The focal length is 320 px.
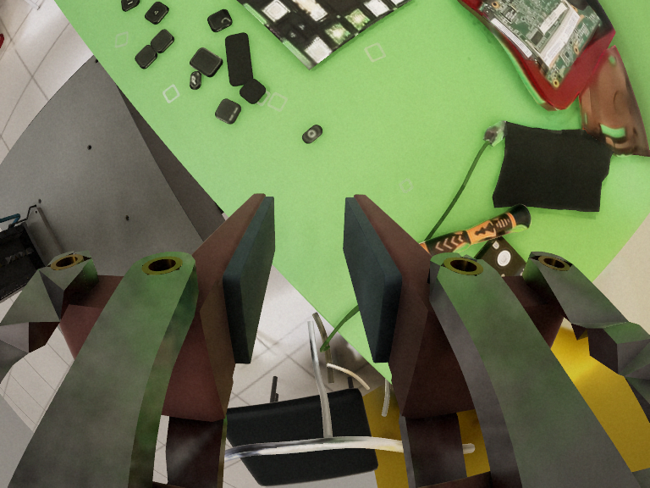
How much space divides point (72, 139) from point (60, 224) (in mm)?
207

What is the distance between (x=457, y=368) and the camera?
0.043 m

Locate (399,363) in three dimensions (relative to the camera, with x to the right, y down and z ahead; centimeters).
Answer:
(1.3, 2.1, 5.2)

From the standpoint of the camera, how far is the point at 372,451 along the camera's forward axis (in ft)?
2.584

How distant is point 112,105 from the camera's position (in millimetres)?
526

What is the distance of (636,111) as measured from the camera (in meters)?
0.196

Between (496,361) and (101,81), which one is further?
(101,81)

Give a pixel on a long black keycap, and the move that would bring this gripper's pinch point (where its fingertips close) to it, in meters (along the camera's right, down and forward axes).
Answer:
(241, 60), offset (-0.052, -0.119, 0.080)

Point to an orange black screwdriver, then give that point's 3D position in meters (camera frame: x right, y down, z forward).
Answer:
(517, 220), at (0.146, -0.018, 0.213)

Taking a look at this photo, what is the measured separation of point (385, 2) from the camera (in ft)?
0.589

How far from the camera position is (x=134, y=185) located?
57.7cm

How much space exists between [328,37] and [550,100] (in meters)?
0.174

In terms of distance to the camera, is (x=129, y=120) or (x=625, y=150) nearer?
(x=625, y=150)

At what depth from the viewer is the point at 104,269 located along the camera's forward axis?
0.622m

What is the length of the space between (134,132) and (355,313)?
1.915ft

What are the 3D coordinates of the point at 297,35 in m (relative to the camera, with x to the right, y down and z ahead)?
(-0.019, -0.141, 0.184)

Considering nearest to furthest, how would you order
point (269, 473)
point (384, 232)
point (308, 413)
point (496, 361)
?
point (496, 361) < point (384, 232) < point (308, 413) < point (269, 473)

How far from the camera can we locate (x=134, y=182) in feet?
1.888

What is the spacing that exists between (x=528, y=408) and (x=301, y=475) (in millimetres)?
1051

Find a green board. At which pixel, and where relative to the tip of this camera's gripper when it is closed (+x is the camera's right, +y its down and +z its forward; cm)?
(559, 24), offset (19.3, -16.9, 5.6)

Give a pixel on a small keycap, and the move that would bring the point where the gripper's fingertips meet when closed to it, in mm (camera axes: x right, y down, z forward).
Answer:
(148, 54), offset (-124, -132, 73)

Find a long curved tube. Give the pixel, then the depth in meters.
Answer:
(316,444), 0.384 meters
